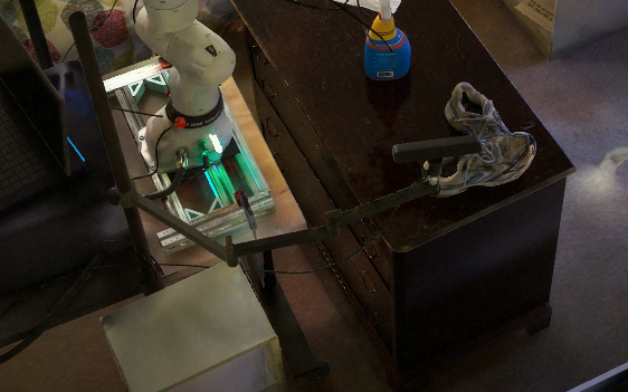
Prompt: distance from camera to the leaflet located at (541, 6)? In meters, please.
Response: 4.59 m

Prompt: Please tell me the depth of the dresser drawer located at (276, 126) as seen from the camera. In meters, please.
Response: 3.99 m

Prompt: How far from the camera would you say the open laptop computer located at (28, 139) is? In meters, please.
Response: 3.19 m

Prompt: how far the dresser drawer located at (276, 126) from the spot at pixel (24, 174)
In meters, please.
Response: 1.01 m

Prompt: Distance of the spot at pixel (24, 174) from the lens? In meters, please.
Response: 3.13 m

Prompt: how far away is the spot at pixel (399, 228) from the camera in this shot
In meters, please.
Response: 3.33 m

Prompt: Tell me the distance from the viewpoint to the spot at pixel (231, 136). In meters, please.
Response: 3.41 m

